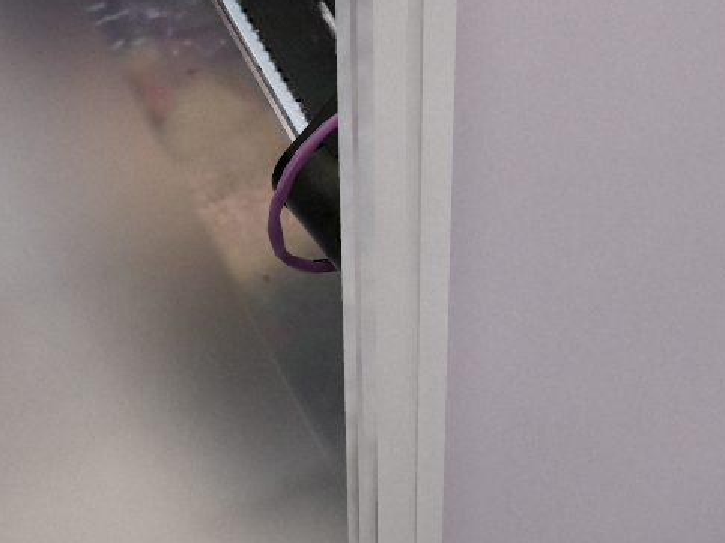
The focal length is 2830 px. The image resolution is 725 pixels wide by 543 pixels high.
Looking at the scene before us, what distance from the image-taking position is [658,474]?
1.36m

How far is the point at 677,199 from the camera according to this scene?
118.0 centimetres

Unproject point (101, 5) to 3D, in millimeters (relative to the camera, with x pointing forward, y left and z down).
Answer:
(2173, 200, -204)

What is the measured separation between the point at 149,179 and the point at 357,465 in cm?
86.2

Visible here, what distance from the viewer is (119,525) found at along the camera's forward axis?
1.90 m

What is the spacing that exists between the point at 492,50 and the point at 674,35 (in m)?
0.09

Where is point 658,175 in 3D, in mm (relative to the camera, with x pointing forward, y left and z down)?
(1159, -121, -39)

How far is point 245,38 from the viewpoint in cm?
215.4

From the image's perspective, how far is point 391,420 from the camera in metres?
1.18

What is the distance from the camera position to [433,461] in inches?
48.09

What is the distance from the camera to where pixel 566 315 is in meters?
1.21

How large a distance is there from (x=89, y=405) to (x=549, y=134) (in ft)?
2.97

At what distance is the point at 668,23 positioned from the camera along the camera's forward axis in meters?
1.08

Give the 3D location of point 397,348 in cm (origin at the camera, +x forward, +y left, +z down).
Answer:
(113.8, -1.4, 3.1)

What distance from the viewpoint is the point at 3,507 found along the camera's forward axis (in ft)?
6.26
